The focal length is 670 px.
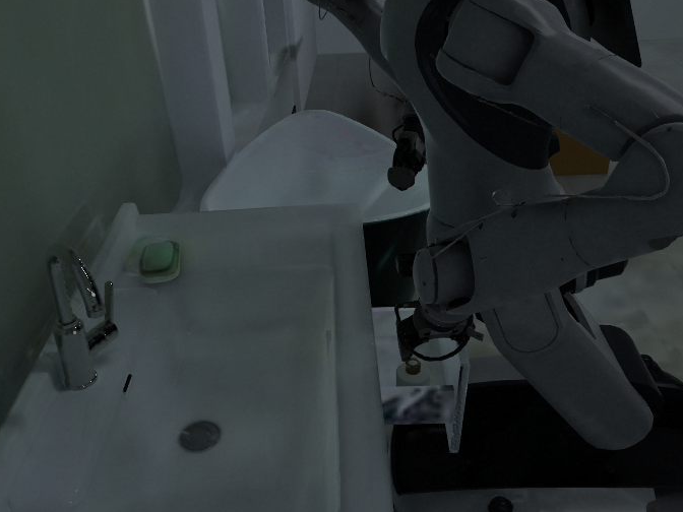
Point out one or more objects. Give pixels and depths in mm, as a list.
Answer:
- chrome tap [69, 341]: 970 mm
- soap dish [157, 276]: 1264 mm
- drain plug [209, 434]: 1111 mm

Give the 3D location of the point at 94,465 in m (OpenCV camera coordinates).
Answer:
(-0.334, 0.283, 0.903)

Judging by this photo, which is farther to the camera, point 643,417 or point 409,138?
point 409,138

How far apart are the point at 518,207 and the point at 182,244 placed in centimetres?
82.7

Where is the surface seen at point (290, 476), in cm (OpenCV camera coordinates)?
(-7.9, 33.9, 103.0)

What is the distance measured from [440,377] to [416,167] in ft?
1.464

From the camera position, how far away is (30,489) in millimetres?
860

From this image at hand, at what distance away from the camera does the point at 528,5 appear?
2.403 feet

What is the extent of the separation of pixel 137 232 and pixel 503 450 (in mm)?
954

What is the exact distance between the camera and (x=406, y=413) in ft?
4.231

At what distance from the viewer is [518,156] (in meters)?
1.020

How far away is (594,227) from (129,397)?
73.2cm

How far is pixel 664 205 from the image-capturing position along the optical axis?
2.008 feet

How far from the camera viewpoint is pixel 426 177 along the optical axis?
6.903ft

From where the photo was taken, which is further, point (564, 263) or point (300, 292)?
point (300, 292)

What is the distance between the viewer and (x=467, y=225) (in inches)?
32.52

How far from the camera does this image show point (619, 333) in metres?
1.398

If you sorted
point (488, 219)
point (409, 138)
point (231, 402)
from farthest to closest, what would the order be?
point (409, 138)
point (231, 402)
point (488, 219)
